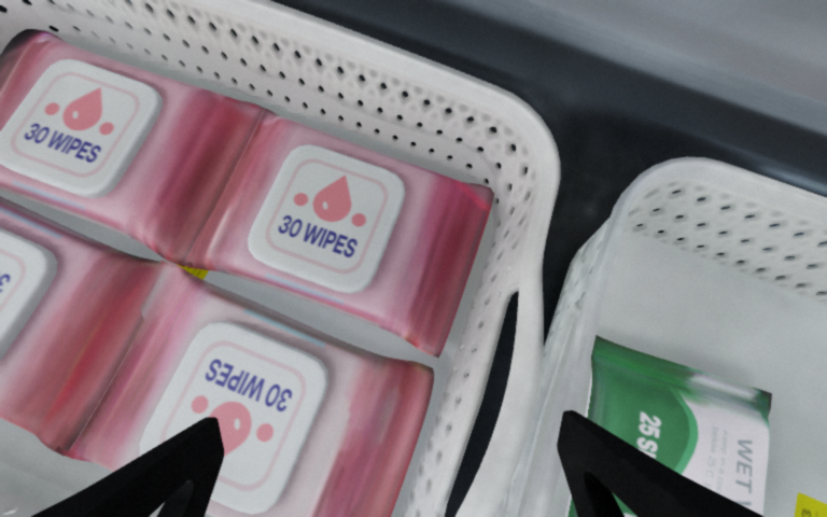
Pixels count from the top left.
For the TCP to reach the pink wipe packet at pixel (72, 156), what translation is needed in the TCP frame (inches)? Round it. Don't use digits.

left seven inches, up three inches, forward five inches

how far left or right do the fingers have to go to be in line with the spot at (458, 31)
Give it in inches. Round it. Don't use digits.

right two inches

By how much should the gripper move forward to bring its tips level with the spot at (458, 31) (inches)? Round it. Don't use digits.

eight inches

